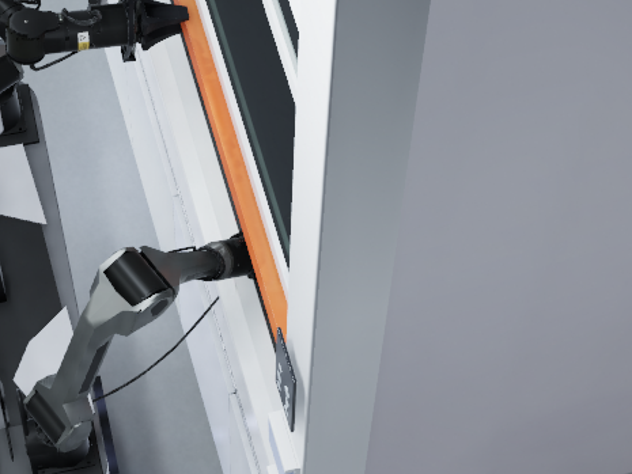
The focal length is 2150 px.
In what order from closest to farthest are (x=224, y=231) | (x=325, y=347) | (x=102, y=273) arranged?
(x=325, y=347) → (x=102, y=273) → (x=224, y=231)

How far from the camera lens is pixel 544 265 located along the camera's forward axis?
2.40 m

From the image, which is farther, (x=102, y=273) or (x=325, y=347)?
(x=102, y=273)

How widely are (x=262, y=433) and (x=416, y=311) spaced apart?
809 millimetres

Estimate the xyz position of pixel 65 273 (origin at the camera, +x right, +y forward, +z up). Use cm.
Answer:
(-39.5, 339.0, -5.8)

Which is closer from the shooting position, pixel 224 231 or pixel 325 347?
pixel 325 347

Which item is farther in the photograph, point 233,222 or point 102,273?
point 233,222

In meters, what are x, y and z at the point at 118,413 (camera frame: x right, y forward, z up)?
(-0.377, 4.100, -0.338)

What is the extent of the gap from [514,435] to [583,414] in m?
0.10

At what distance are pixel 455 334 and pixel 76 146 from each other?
198.9 cm

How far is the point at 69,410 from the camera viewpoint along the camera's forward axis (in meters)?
3.08

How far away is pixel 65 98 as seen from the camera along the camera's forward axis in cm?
441.4

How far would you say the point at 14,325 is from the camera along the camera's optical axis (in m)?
3.34

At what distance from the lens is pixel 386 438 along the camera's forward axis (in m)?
2.75

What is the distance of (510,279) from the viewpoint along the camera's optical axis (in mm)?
2408

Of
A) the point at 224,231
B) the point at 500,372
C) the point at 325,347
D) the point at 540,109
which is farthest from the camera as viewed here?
the point at 224,231

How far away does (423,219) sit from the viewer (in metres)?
2.21

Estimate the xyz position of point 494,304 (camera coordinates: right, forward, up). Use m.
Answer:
(0.204, 2.461, -0.078)

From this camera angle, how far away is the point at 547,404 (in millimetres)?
2803

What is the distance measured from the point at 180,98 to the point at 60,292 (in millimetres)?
363

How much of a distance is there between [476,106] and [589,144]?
187mm

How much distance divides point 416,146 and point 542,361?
0.67 m

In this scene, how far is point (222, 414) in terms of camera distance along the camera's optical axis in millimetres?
3674
